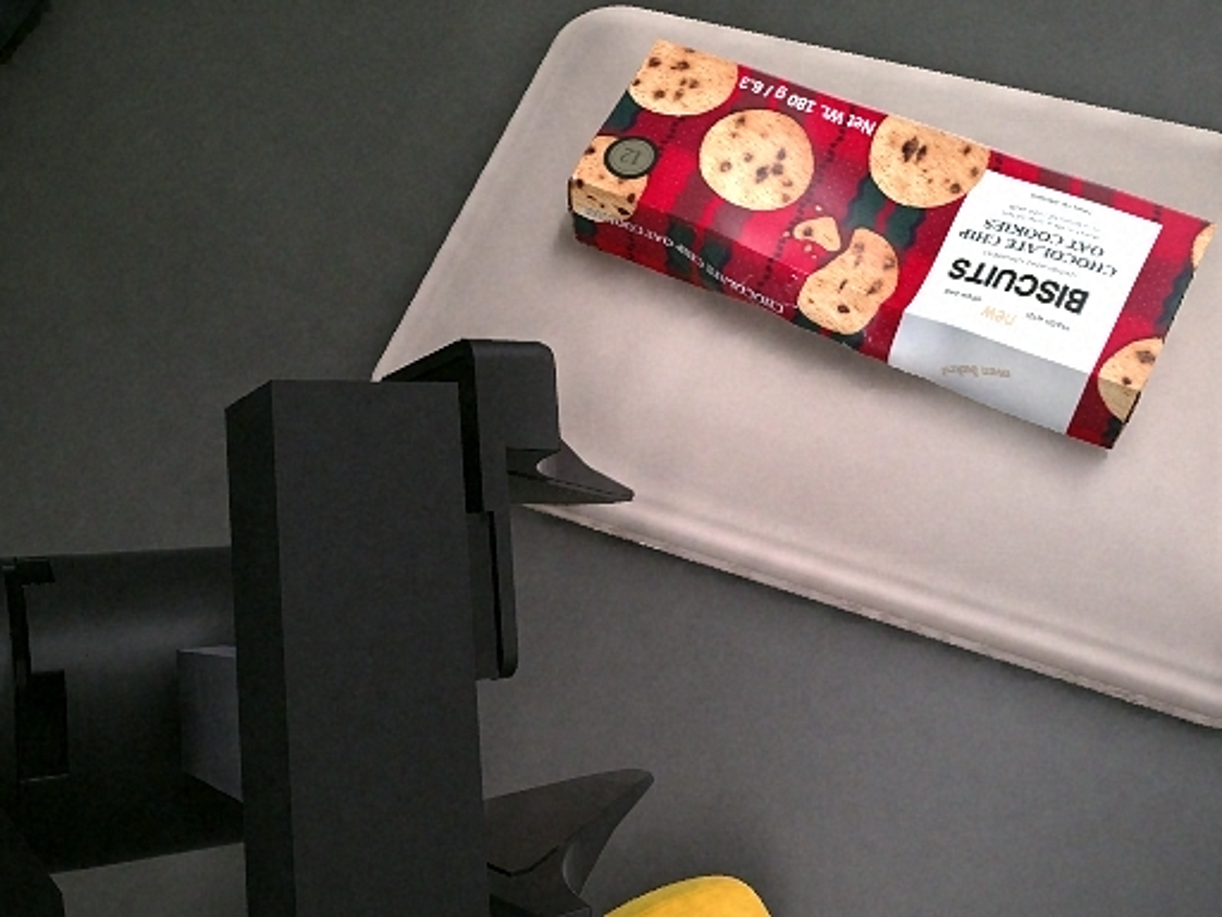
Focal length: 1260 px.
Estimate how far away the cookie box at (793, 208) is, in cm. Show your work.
Actual size ≈ 23.1 cm
Endpoints: (592, 139), (1164, 337)
Size in pixels = √((1164 - 592)² + (337 - 139)²) = 605 px
Distance from the camera = focal length · actual size / size in pixels = 1260 · 23.1 / 605 = 48.1 cm
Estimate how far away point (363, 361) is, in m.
0.541
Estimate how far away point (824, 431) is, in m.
0.486
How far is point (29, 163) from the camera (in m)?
0.611
